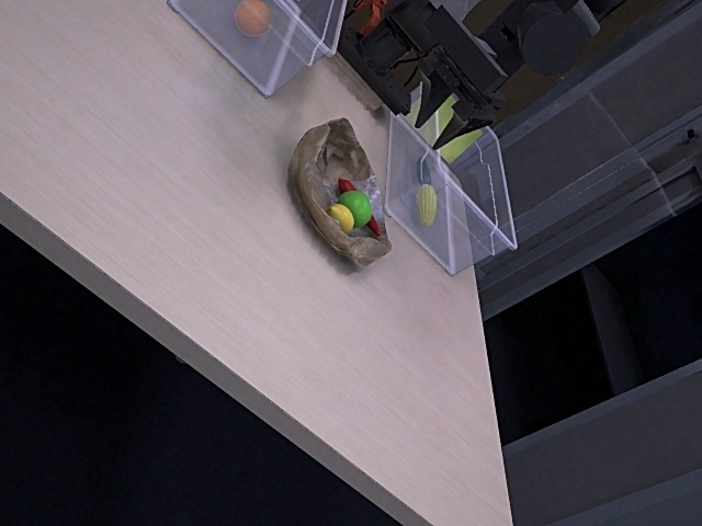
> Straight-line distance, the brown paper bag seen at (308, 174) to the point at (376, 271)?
Roughly 6.2 in.
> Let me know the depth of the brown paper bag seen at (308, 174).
Roughly 30.8 in.
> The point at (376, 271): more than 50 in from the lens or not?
Nope.
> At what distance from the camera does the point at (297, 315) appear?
Roughly 27.3 in.
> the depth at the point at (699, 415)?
Roughly 76.7 in.
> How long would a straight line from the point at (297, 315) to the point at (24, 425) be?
Roughly 30.1 in.
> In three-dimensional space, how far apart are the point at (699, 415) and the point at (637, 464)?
Roughly 8.6 in.
